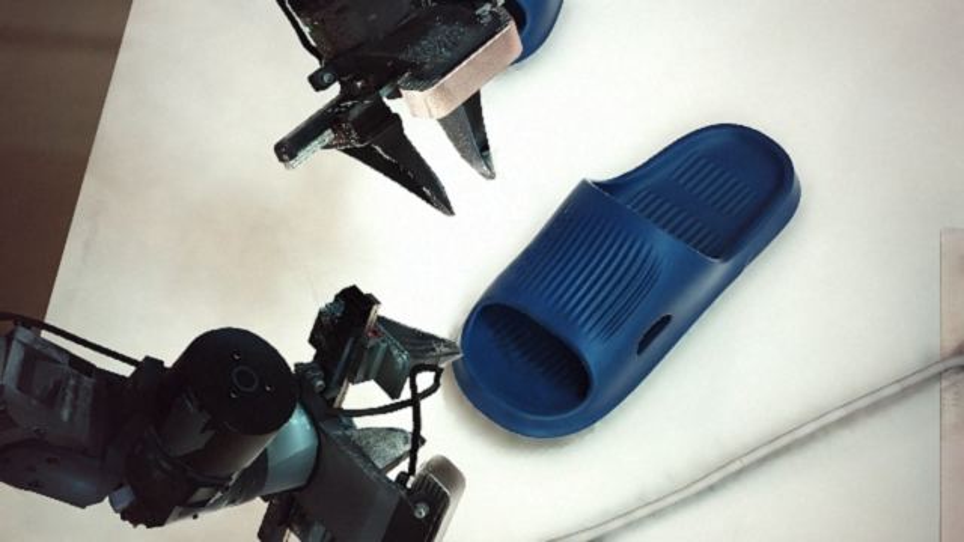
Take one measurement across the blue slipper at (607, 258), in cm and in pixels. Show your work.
Real size ~ 10.8 cm
Edges: (556, 210), (686, 331)
Size in the image = sqrt((686 - 556)**2 + (331 - 210)**2) = 178 px
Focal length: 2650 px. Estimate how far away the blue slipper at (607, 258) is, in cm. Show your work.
Depth = focal length * real size / size in the image = 2650 * 10.8 / 178 = 160.8 cm
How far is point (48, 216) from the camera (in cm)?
266.7
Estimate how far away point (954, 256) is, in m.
1.660
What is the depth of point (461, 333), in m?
1.589
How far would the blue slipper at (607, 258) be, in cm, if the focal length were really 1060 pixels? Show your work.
Depth = focal length * real size / size in the image = 1060 * 10.8 / 178 = 64.3 cm
